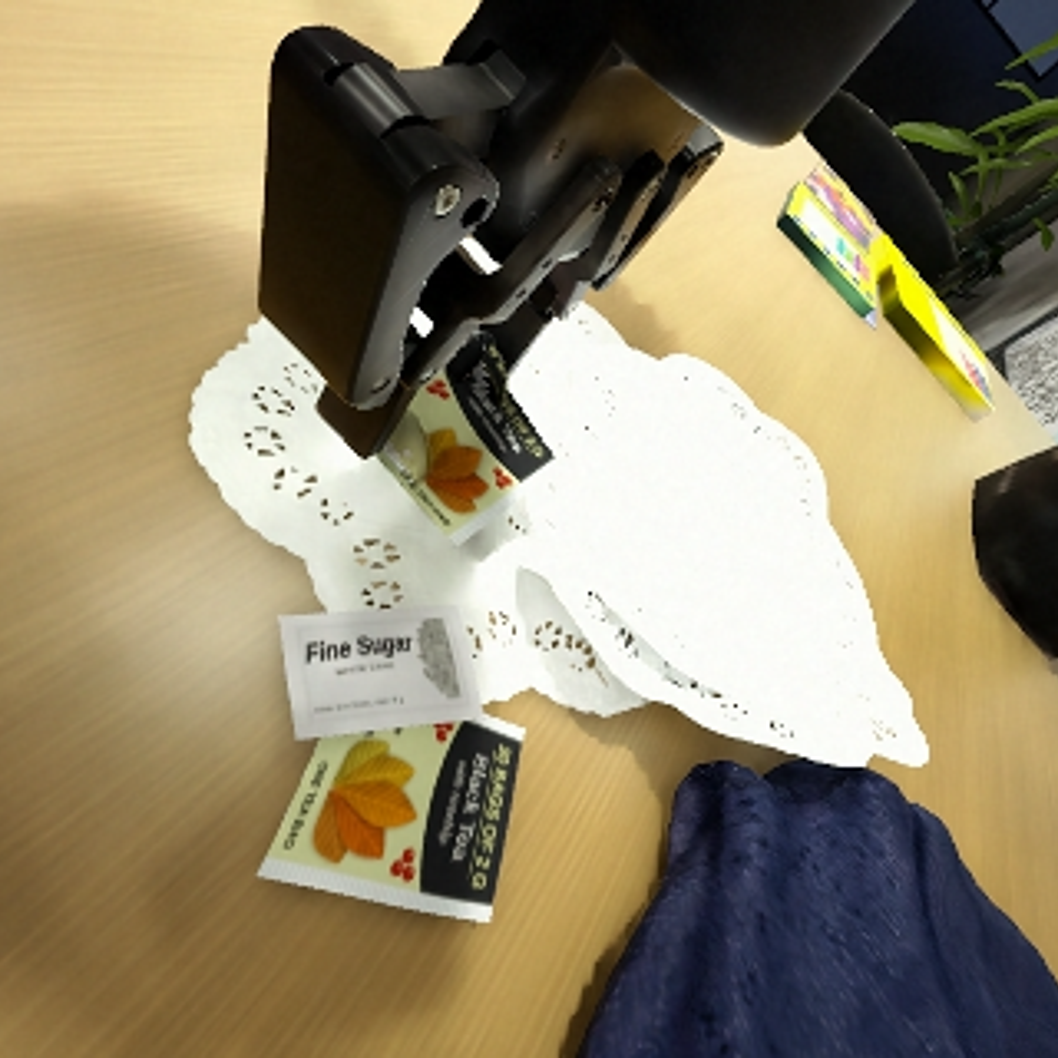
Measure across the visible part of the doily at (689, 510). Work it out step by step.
True span ≈ 23.6 cm
Opposite edges: (563, 393), (911, 716)
Span in the image = √((911 − 563)² + (716 − 393)²) = 475 px
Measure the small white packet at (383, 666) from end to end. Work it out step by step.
True span ≈ 5.5 cm
Opposite edges: (287, 678), (469, 657)
Span in the image = √((469 − 287)² + (678 − 657)²) = 183 px
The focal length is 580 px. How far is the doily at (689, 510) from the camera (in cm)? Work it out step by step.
Distance = focal length × true span / span in the image = 580 × 23.6 / 475 = 28.8 cm
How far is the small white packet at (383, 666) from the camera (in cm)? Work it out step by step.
Distance = focal length × true span / span in the image = 580 × 5.5 / 183 = 17.4 cm
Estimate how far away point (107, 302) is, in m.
0.188
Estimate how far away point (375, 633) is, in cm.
18.5
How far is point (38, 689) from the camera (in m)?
0.137
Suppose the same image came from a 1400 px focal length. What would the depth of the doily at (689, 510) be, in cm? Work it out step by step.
Distance = focal length × true span / span in the image = 1400 × 23.6 / 475 = 69.6 cm
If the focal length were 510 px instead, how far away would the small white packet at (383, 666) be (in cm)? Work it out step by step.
Distance = focal length × true span / span in the image = 510 × 5.5 / 183 = 15.3 cm
